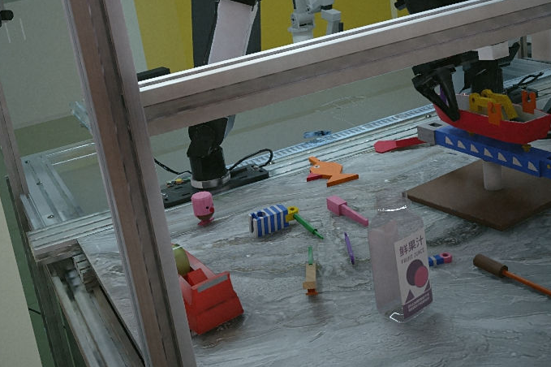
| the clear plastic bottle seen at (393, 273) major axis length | 151 millimeters |
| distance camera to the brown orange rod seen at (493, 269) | 925 millimeters |
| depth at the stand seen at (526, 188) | 1129 millimeters |
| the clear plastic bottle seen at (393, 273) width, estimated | 65 millimeters |
